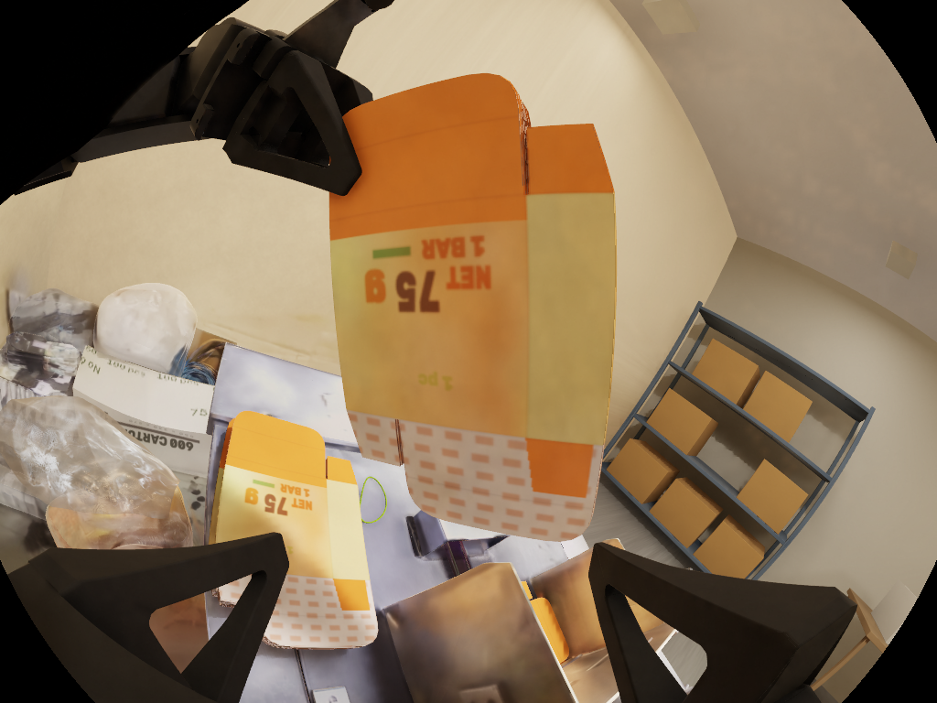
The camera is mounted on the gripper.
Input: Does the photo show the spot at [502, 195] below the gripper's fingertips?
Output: no
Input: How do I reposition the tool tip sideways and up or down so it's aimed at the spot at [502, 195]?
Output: right 0.02 m / up 0.12 m
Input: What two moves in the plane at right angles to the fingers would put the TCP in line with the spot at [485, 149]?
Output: right 0.02 m / up 0.14 m
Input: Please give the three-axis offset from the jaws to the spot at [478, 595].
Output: right 0.02 m / down 0.10 m / forward 0.09 m
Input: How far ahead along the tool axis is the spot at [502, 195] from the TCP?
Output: 0.03 m
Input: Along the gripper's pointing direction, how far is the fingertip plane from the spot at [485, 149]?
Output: 0.03 m
